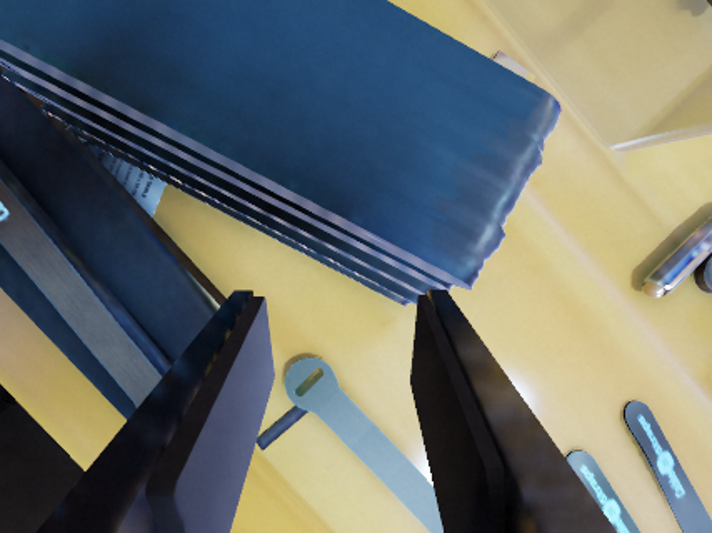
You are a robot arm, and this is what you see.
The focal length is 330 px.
1. Is the strap located at x=371, y=452 nearer the camera than the point at x=449, y=177, or is it the reverse?
point at x=449, y=177
2. Is the point at x=305, y=9 nearer the camera than the small screwdriver located at x=659, y=278, or is it the reverse?
point at x=305, y=9
3. Is the point at x=324, y=32 nearer the camera than the point at x=315, y=413, or is it the reverse?
point at x=324, y=32
4. Is the point at x=462, y=250 nearer the camera than the point at x=95, y=282, or is it the reverse?
point at x=462, y=250
5. Let me know the depth of the point at x=270, y=85. Measure in cm. Digits only.
10.0
6. How far is the small screwdriver located at x=659, y=278 to the point at x=315, y=413? Measure in cm. Digits only.
21.8
